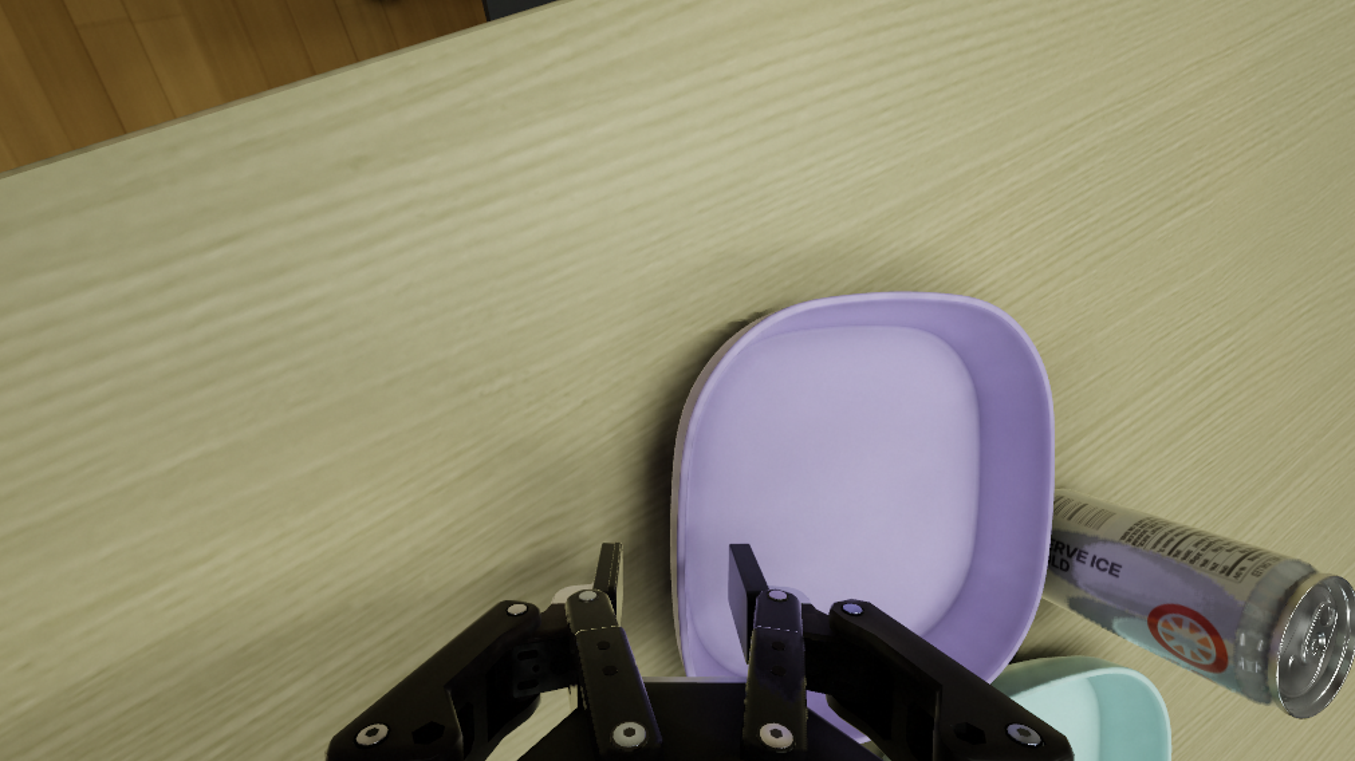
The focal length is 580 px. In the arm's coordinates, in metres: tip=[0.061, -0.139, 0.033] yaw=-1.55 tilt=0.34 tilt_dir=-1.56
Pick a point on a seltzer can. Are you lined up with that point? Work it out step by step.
Seltzer can: pixel (1169, 572)
Spot straight below the gripper: (646, 534)
Error right in the image ≈ 0.199 m
Error up in the image ≈ -0.016 m
Image right, in the arm's axes = (cos(yaw), sin(yaw)) = (cos(-1.55), sin(-1.55)) = (0.021, -1.000)
Image up, in the arm's axes = (-sin(yaw), cos(yaw)) = (1.000, 0.021)
Move = error right * image right + error up * image up = 0.199 * (0.021, -1.000) + (-0.016) * (1.000, 0.021) = (-0.012, -0.199) m
New position = tip + move = (0.061, -0.139) + (-0.012, -0.199) = (0.049, -0.338) m
Length of the move = sqrt((-0.012)^2 + (-0.199)^2) = 0.199 m
Lined up (within 0.02 m)? 0.199 >= 0.02, so no
